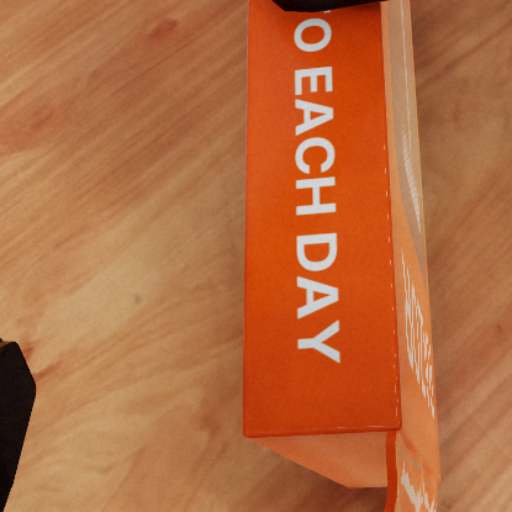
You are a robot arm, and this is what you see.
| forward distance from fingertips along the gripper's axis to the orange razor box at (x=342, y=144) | 0.041 m |
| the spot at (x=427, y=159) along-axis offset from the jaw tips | 0.123 m |
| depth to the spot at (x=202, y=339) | 0.235 m |
